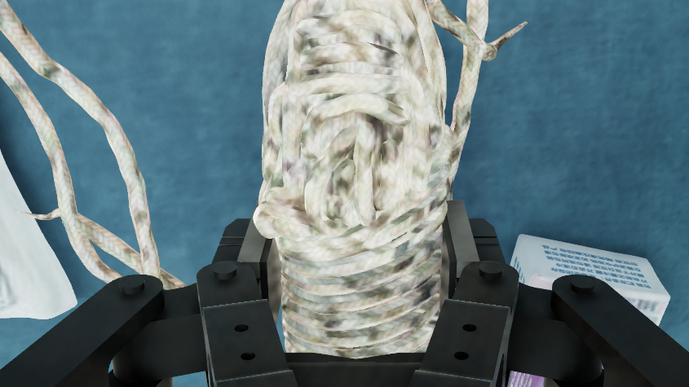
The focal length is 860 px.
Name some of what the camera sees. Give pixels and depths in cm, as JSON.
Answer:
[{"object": "beige braided rope", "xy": [380, 156], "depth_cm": 18.6}]

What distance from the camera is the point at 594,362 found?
0.176m

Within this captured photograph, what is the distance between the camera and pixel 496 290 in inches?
6.86

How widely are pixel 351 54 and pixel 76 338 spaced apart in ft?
0.249

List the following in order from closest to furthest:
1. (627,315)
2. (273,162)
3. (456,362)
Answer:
(456,362) → (627,315) → (273,162)

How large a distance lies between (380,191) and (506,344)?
1.78 inches

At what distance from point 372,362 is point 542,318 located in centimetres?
4.1

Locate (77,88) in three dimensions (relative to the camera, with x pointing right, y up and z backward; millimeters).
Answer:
(-64, 25, -209)

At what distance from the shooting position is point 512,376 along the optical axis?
38.8 cm

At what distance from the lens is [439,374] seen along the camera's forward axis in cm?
13.6

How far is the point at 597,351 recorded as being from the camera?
160 mm

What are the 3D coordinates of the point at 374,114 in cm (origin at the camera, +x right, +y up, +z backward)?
(0.6, 1.7, -18.0)

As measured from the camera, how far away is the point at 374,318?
0.658 ft

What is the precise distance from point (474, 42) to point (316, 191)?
1.98 inches

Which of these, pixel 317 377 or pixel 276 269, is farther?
pixel 276 269

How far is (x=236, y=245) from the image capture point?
0.677 ft

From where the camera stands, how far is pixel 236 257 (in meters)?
0.200

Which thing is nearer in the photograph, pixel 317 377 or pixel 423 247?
pixel 317 377
